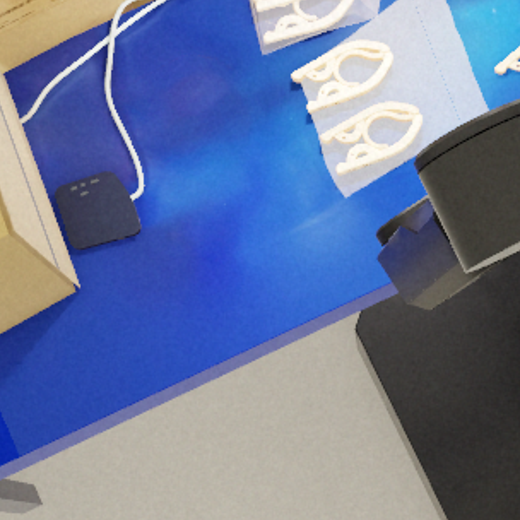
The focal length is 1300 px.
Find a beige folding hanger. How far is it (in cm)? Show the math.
Location: (382, 50)
Endpoints: (334, 49), (357, 95)
Apparent span = √((357 − 334)² + (95 − 49)²) = 51 px
True span ≈ 6.8 cm
Depth = focal length × true span ÷ apparent span = 1300 × 6.8 ÷ 51 = 173.3 cm
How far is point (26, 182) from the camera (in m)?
1.546
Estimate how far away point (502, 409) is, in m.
2.123
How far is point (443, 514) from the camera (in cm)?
212.2
